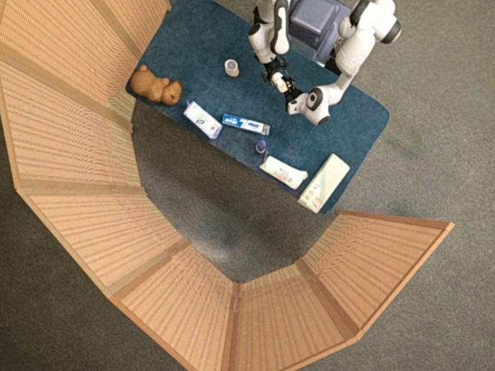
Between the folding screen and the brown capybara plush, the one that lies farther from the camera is the brown capybara plush.
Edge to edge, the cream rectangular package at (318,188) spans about 0.13 m.
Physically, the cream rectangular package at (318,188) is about 0.32 m in length.
